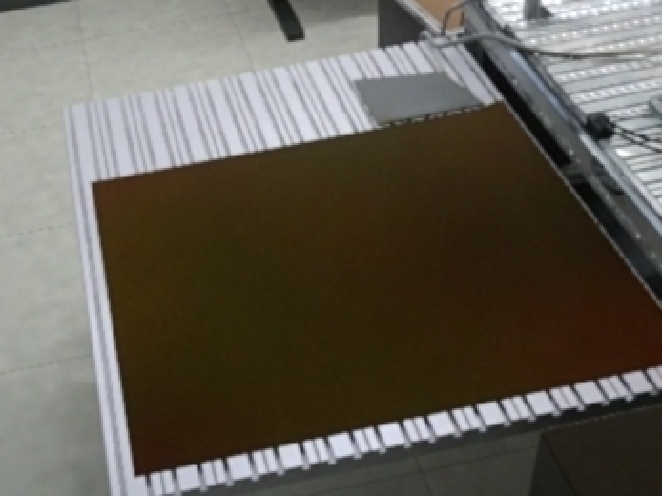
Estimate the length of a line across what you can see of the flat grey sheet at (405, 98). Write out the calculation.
Real size ~ 23.5 cm
Edge pixels: (364, 102), (470, 93)
Apparent size = sqrt((470 - 364)**2 + (102 - 93)**2) = 106 px
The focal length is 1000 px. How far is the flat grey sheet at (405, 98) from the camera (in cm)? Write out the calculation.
Depth = focal length * real size / apparent size = 1000 * 23.5 / 106 = 221.7 cm
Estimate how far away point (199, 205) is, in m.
2.009
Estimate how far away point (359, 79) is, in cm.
228.8
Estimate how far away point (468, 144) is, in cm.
207.4
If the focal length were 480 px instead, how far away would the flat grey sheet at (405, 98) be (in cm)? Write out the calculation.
Depth = focal length * real size / apparent size = 480 * 23.5 / 106 = 106.4 cm
